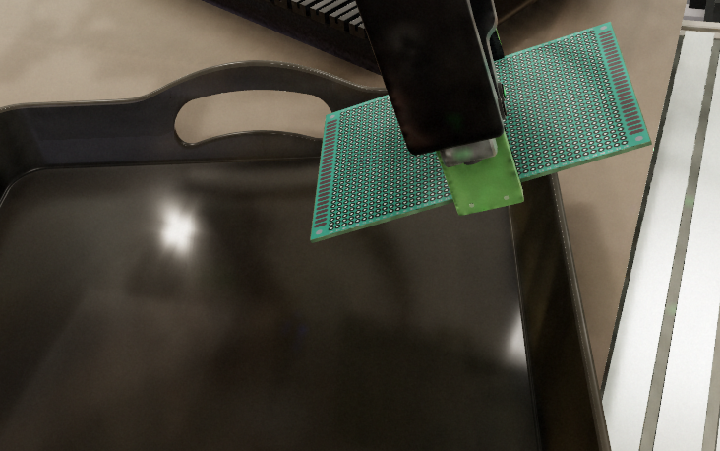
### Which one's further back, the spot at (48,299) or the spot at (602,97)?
spot at (48,299)

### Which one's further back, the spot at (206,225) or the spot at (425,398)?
spot at (206,225)

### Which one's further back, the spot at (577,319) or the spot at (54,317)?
spot at (54,317)

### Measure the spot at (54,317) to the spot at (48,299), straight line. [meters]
0.012

